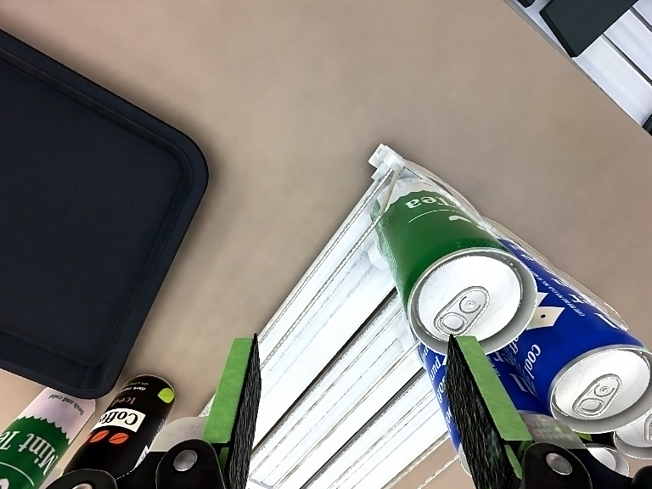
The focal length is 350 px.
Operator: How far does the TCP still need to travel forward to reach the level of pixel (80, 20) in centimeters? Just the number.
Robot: 17.0
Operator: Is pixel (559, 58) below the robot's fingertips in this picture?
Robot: no
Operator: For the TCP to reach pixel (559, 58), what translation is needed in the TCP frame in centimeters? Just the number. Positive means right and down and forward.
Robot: [+14.9, -10.7, +16.7]
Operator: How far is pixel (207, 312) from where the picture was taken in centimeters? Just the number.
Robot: 31.8
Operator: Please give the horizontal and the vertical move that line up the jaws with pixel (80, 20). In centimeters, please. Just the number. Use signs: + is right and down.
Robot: [-17.0, -12.9]
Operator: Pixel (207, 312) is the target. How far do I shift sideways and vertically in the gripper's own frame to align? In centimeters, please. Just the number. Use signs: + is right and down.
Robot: [-11.6, +9.7]
